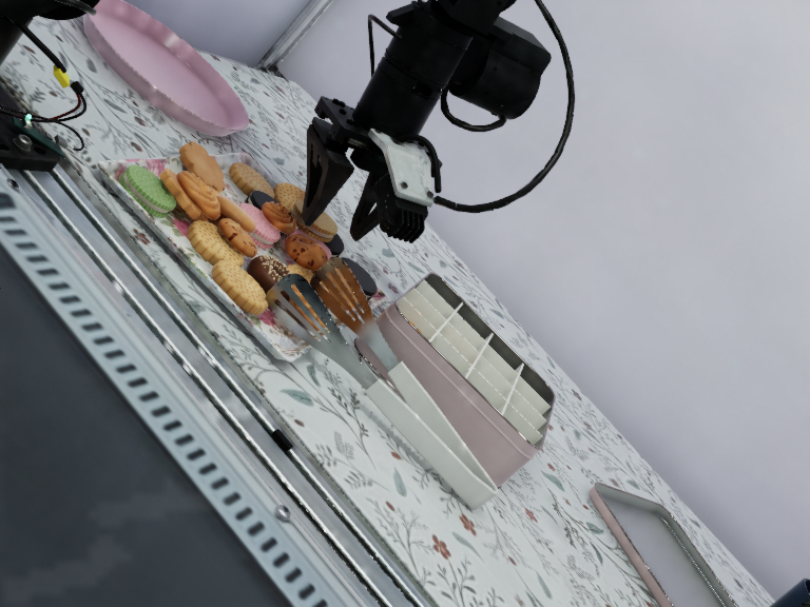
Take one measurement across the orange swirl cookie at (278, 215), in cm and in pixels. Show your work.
Real size ≈ 3.8 cm
Endpoints: (265, 202), (294, 231)
Size in pixels = sqrt((294 - 265)^2 + (231 - 202)^2) = 41 px
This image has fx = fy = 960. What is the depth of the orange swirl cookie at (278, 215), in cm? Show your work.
Depth = focal length * real size / size in pixels = 960 * 3.8 / 41 = 89.0 cm
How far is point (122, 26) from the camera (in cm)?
101.3
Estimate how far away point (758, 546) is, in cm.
126.7
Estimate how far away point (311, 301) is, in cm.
73.5
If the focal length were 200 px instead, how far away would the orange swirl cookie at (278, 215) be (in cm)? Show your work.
Depth = focal length * real size / size in pixels = 200 * 3.8 / 41 = 18.5 cm
